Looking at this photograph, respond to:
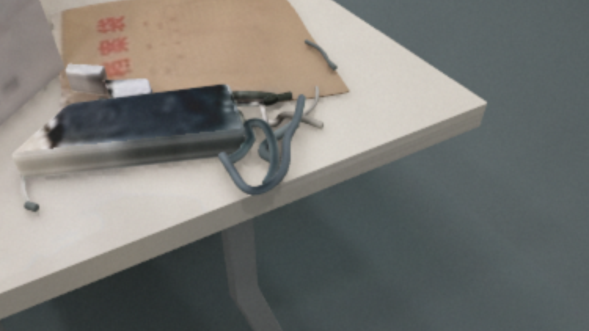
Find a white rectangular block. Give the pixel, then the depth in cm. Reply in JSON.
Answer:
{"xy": [85, 72], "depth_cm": 75.4}

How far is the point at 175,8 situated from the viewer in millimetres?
918

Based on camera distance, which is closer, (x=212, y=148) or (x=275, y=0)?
(x=212, y=148)

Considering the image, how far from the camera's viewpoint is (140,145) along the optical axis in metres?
0.666

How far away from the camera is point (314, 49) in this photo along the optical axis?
0.849 m

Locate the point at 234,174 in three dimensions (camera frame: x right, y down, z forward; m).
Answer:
(-0.066, 0.010, 0.645)

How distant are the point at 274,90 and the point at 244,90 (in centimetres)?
3.9

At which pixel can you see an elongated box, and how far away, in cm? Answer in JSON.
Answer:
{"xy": [52, 148], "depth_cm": 65.5}

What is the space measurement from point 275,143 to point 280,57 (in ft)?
0.640

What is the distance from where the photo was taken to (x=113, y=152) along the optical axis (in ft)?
2.190

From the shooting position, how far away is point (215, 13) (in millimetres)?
910

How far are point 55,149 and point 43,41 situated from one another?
197mm

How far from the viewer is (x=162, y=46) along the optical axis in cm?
85.2

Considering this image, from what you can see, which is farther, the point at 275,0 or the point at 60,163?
the point at 275,0

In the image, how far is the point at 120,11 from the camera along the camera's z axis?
2.988ft

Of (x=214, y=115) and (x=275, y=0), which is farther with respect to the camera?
(x=275, y=0)

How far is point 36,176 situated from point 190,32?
32.5cm

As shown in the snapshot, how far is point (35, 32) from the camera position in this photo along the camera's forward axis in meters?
0.754

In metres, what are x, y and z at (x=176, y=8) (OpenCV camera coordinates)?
(-0.183, -0.243, 0.918)
